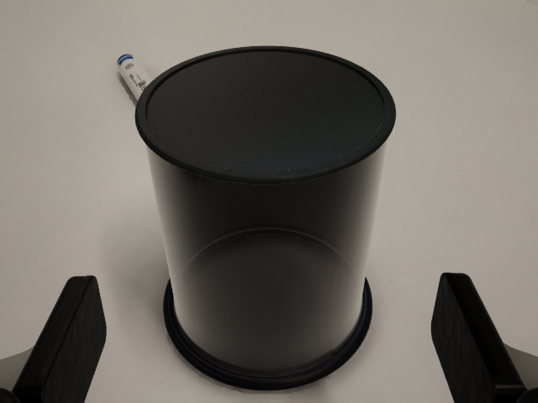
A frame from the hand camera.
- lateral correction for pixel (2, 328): left
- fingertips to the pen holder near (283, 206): right 0.4 cm, up 1.4 cm, forward 1.1 cm
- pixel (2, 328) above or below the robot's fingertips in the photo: below
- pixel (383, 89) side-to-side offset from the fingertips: right 3.8 cm
